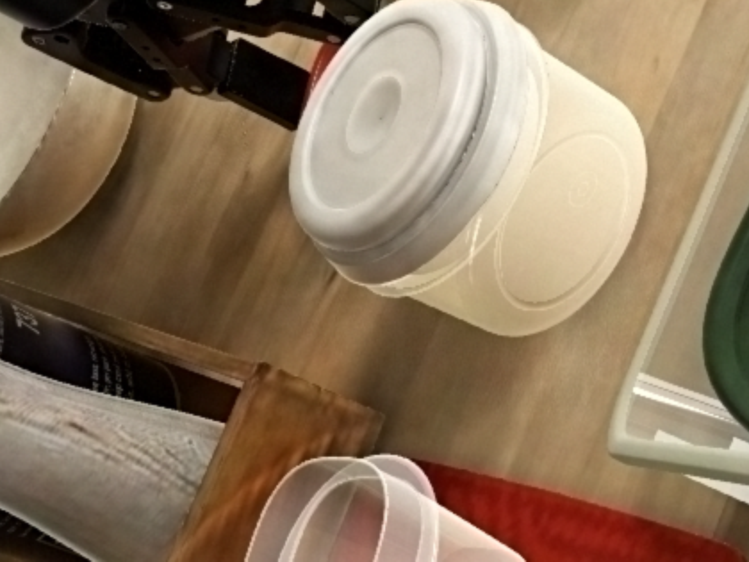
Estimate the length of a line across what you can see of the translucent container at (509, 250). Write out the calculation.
Physical size ≈ 8.3 cm
Opposite edges: (453, 315), (601, 89)
Size in the image = √((601 − 453)² + (315 − 89)²) = 270 px
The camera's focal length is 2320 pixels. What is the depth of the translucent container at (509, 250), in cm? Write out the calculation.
Depth = focal length × physical size ÷ size in the image = 2320 × 8.3 ÷ 270 = 71.3 cm
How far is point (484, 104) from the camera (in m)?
0.671
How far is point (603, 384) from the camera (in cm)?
69.3
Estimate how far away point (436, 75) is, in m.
0.679
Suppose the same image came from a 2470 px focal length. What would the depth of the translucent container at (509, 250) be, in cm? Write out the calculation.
Depth = focal length × physical size ÷ size in the image = 2470 × 8.3 ÷ 270 = 75.9 cm
